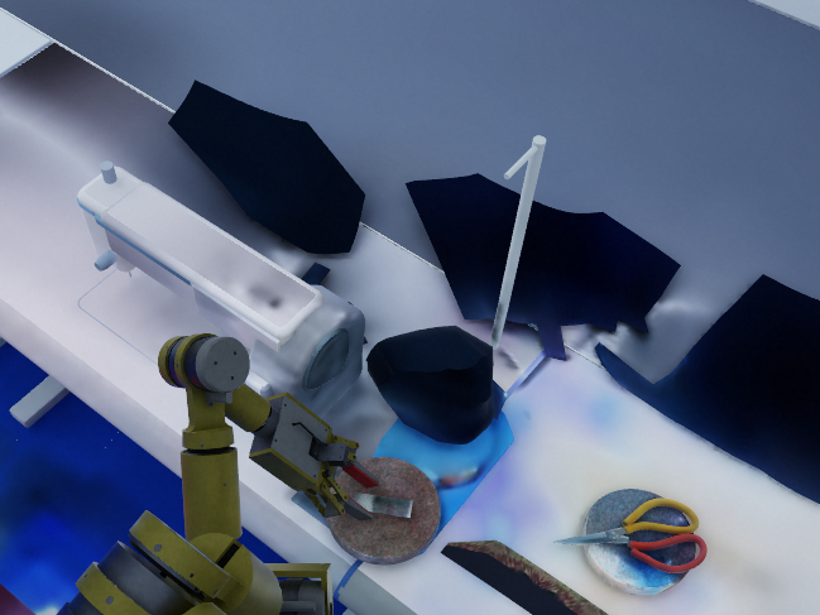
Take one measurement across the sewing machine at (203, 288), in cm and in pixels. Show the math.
Real span ≈ 48.4 cm
Edges: (84, 218), (357, 379)
Span in the image = sqrt((357 - 84)^2 + (379 - 218)^2) = 317 px
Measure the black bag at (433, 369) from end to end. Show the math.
Real span ≈ 17.5 cm
Edges: (420, 329), (457, 444)
Span in the image = sqrt((457 - 420)^2 + (444 - 329)^2) = 121 px
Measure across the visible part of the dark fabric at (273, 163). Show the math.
Real span ≈ 18.6 cm
Edges: (233, 199), (313, 130)
Span in the image = sqrt((313 - 233)^2 + (199 - 130)^2) = 106 px
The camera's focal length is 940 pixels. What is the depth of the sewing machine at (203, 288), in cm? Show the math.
Distance = focal length * real span / span in the image = 940 * 48.4 / 317 = 143.5 cm
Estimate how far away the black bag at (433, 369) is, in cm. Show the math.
Distance = focal length * real span / span in the image = 940 * 17.5 / 121 = 136.0 cm
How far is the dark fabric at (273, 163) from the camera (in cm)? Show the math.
Distance = focal length * real span / span in the image = 940 * 18.6 / 106 = 164.9 cm
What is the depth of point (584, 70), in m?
1.870
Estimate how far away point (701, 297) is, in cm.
155.8
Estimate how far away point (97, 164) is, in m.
1.742
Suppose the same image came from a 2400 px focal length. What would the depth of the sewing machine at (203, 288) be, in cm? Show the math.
Distance = focal length * real span / span in the image = 2400 * 48.4 / 317 = 366.4 cm
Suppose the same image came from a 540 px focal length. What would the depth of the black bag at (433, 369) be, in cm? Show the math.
Distance = focal length * real span / span in the image = 540 * 17.5 / 121 = 78.1 cm
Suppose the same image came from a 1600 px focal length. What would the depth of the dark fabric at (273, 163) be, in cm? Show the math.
Distance = focal length * real span / span in the image = 1600 * 18.6 / 106 = 280.8 cm
